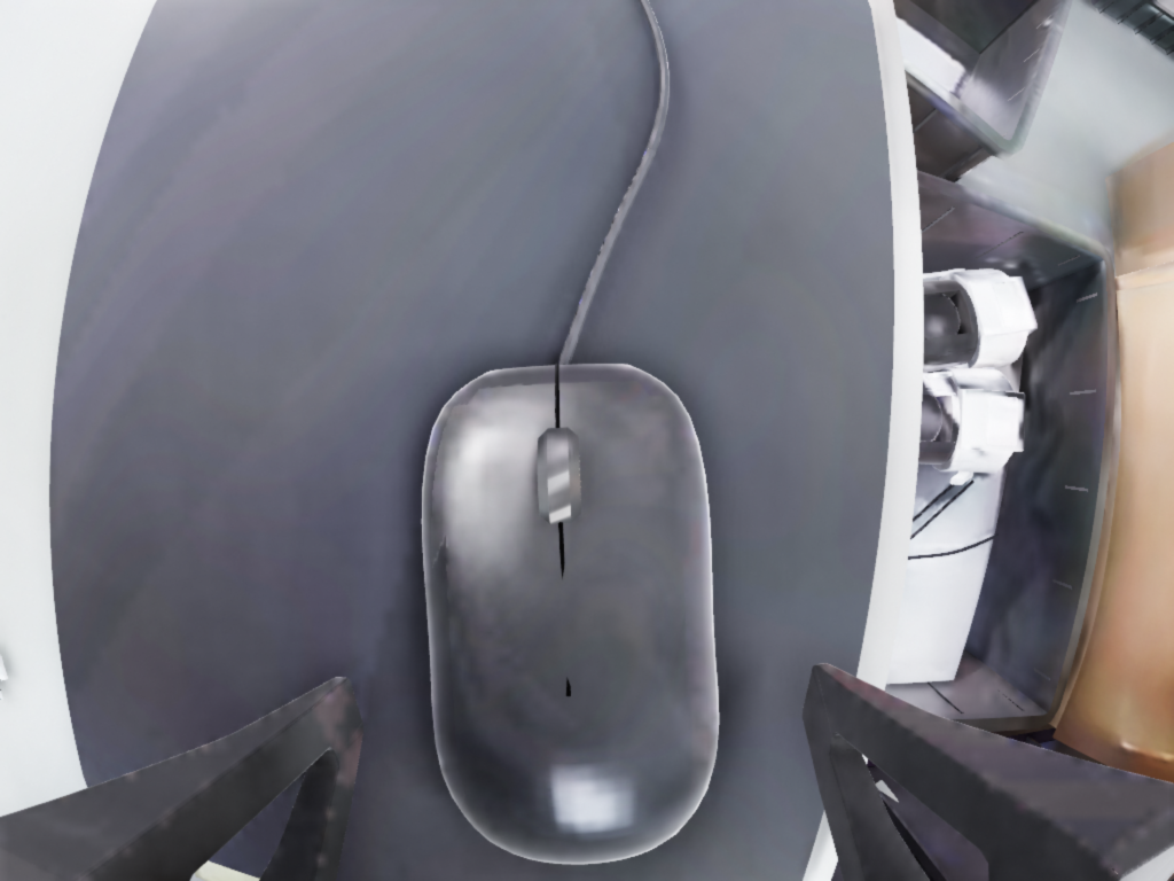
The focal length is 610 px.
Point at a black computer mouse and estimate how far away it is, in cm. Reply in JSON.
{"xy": [571, 628], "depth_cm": 9.4}
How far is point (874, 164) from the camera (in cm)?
13.0
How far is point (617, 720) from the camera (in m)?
0.093
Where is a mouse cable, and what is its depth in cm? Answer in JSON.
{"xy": [588, 290], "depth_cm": 12.4}
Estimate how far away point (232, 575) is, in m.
0.129
